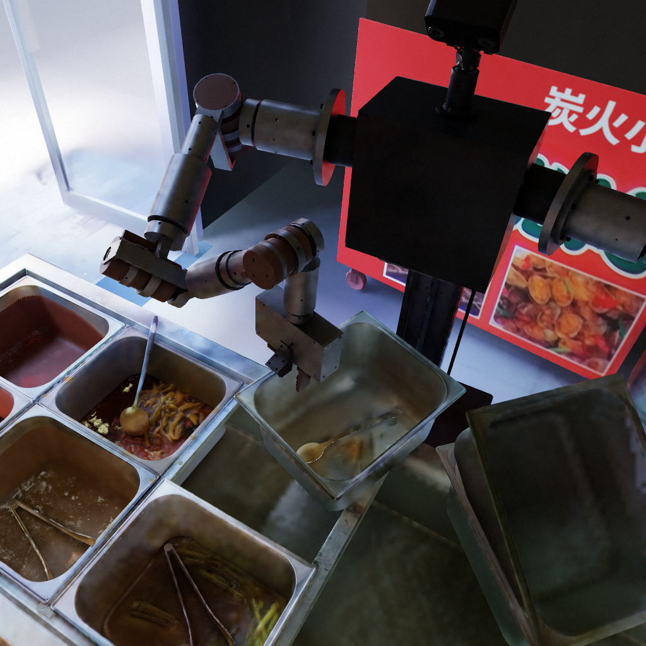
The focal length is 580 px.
Operator: Out of the steel food tray at column 93, row 406 and the empty metal trays at column 478, row 549, which one is the farther away?
A) the steel food tray B) the empty metal trays
Robot: A
Operator: Find the depth of the long ladle at column 136, row 416.
A) 123.1 cm B) 259.2 cm
Robot: A
Operator: From the camera's viewpoint, is the spot at pixel column 118, row 584 closer in than the spot at pixel column 97, row 503?
A) No B) Yes
Robot: B
Operator: Along the viewing direction, how far away is the spot at pixel column 462, row 614?
A) 316.8 cm B) 184.2 cm C) 544.7 cm D) 107.2 cm
Robot: D
Operator: For the log: distance between the steel food tray at column 93, row 406 and the long ladle at column 136, row 416?
A) 14.3 cm B) 29.6 cm
Robot: A
Operator: Quick check: how far is the serving spoon at column 308, row 450 from the empty metal trays at column 478, row 549?
A) 304.5 cm B) 36.0 cm C) 149.5 cm D) 73.4 cm
Robot: B
